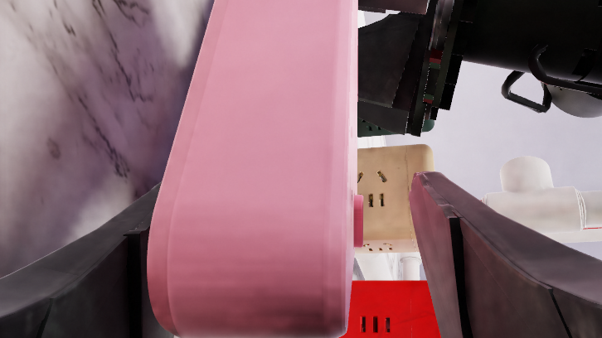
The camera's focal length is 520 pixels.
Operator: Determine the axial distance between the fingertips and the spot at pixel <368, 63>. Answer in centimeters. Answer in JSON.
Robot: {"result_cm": 11.3}
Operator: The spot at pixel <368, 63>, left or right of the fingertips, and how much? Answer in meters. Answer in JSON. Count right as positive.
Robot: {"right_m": 0.035}
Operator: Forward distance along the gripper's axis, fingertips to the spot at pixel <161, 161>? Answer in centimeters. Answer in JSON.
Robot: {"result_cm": 2.9}
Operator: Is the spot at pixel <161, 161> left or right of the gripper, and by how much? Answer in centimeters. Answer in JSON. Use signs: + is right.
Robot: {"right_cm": -5.1}
